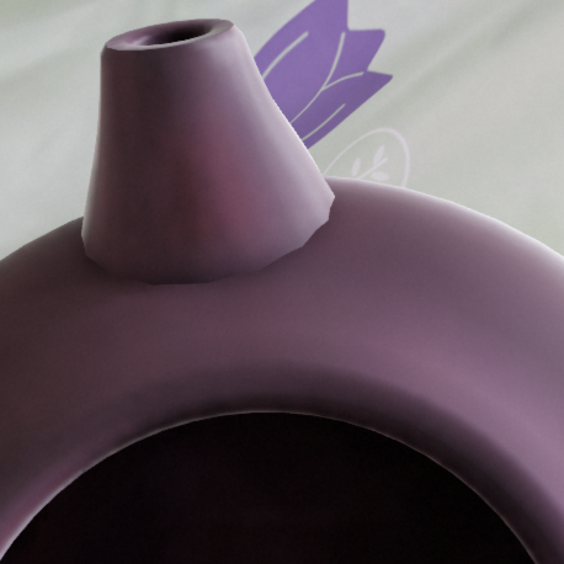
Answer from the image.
What's the distance to the spot at column 406, row 281 from the camera position?
7.1 centimetres
I want to know how far the spot at column 306, row 381 is from the spot at column 191, row 95.
1.9 centimetres
Estimate the distance from the camera to the spot at column 191, row 95.
6.8 centimetres
Tell me the distance from the viewpoint to the spot at column 306, row 381.
6.6 centimetres
Need to know the nearer one: the spot at column 161, row 480 or the spot at column 306, row 222.
the spot at column 306, row 222
Nearer to camera: the spot at column 334, row 504, or the spot at column 538, row 384?
the spot at column 538, row 384
The spot at column 334, row 504 is how far from the spot at column 406, row 281?
4.7 centimetres
